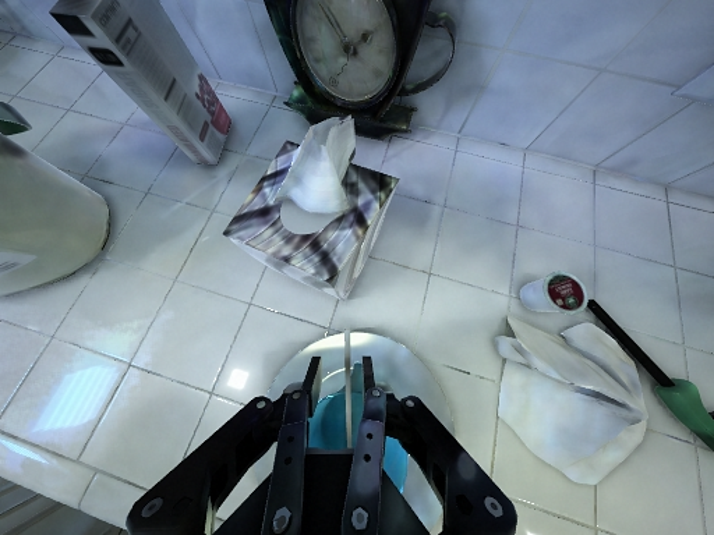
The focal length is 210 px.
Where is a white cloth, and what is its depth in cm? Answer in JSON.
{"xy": [565, 410], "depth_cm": 23.6}
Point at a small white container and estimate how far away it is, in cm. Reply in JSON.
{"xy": [541, 293], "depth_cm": 24.2}
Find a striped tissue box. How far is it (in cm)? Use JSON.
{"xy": [304, 248], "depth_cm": 15.9}
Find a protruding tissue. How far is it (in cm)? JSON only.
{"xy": [324, 163], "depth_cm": 13.2}
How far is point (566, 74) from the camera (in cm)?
24.9
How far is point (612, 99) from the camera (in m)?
0.26
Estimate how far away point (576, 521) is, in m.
0.22
